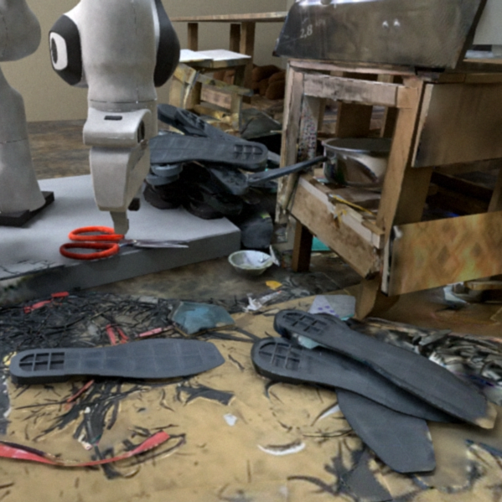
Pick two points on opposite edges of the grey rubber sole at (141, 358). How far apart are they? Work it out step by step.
Actual span: about 28.3 cm
Opposite edges: (9, 366), (221, 354)
Span in pixels = sqrt((221 - 9)^2 + (366 - 354)^2) = 212 px
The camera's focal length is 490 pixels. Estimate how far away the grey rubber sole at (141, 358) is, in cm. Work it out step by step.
Depth = focal length * actual span / span in pixels = 490 * 28.3 / 212 = 65.4 cm
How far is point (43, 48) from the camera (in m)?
2.278
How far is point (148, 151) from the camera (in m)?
0.743
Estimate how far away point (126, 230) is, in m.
0.650
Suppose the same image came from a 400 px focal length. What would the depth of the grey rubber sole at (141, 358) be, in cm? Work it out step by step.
Depth = focal length * actual span / span in pixels = 400 * 28.3 / 212 = 53.4 cm
